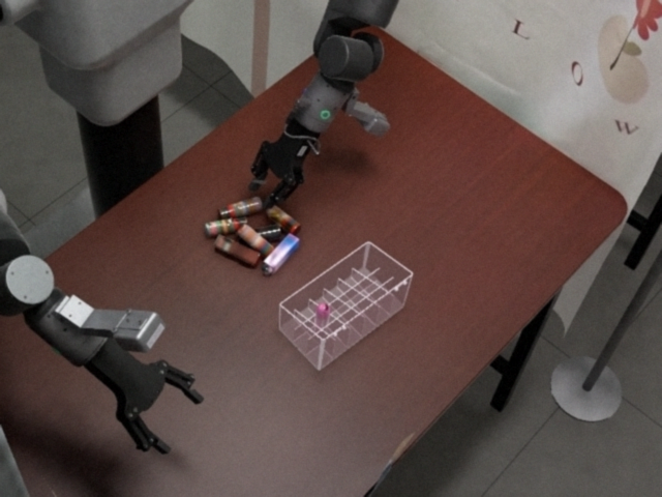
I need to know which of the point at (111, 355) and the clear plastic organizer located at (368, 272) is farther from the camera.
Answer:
The clear plastic organizer located at (368, 272)
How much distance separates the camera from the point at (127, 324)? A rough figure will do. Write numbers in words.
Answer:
One hundred twenty-four centimetres
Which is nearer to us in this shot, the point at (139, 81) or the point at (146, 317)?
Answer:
The point at (146, 317)
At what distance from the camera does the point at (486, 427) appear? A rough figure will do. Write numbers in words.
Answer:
Two hundred thirty-nine centimetres
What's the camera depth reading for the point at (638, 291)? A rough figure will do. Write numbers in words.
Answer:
Two hundred eleven centimetres
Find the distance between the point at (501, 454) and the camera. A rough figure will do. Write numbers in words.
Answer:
Two hundred thirty-six centimetres
